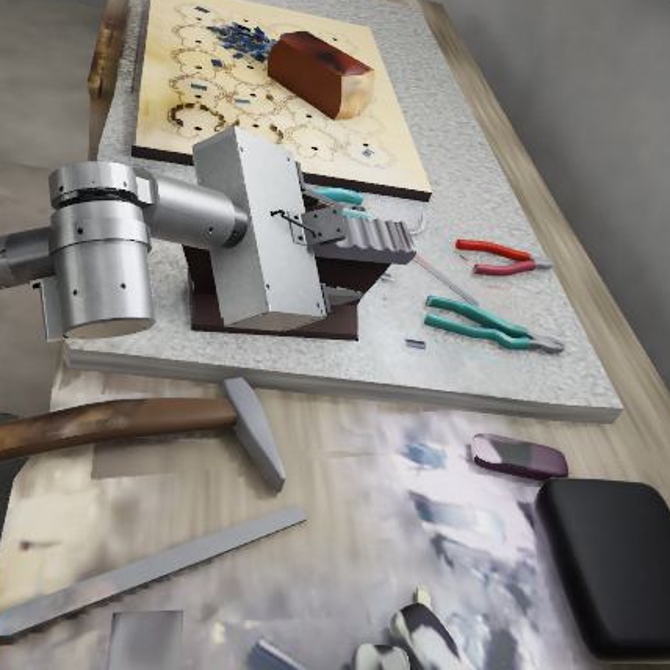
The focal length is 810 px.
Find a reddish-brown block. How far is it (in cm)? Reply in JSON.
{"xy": [307, 72], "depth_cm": 123.8}
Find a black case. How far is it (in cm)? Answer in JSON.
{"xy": [619, 601], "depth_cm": 70.3}
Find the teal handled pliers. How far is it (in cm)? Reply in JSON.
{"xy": [504, 332], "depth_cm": 96.3}
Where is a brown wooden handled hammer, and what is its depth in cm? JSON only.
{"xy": [44, 434], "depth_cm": 68.9}
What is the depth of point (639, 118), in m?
1.357
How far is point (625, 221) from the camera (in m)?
1.361
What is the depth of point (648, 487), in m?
0.826
